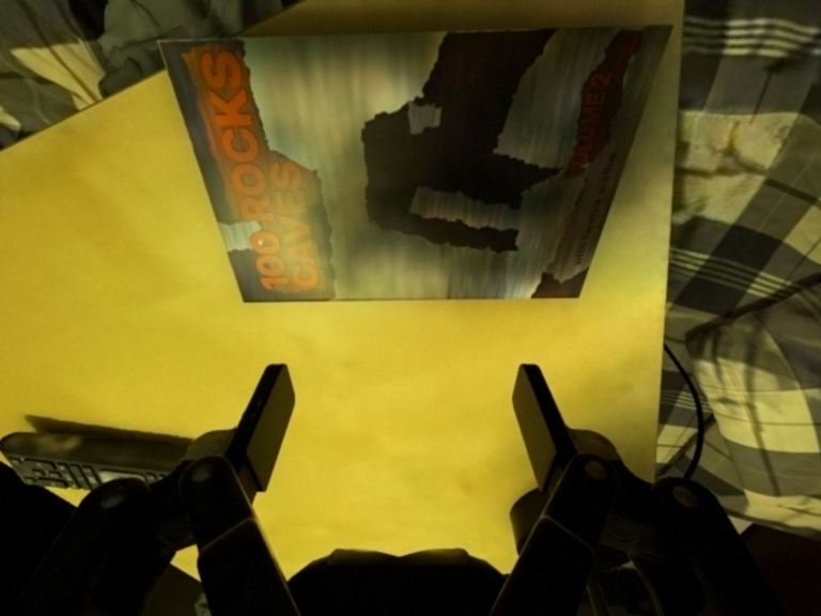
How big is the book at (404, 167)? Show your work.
Actual size ≈ 16.9 cm
Edge pixels: (201, 174), (626, 161)
Apparent size = sqrt((626 - 201)^2 + (174 - 161)^2) = 425 px
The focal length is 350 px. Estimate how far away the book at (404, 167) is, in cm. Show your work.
Depth = focal length * actual size / apparent size = 350 * 16.9 / 425 = 13.9 cm
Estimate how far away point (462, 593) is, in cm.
6.9
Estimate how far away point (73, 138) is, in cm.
16.3
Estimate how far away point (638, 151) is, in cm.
16.0
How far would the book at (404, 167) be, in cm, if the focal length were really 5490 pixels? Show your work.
Depth = focal length * actual size / apparent size = 5490 * 16.9 / 425 = 218.3 cm
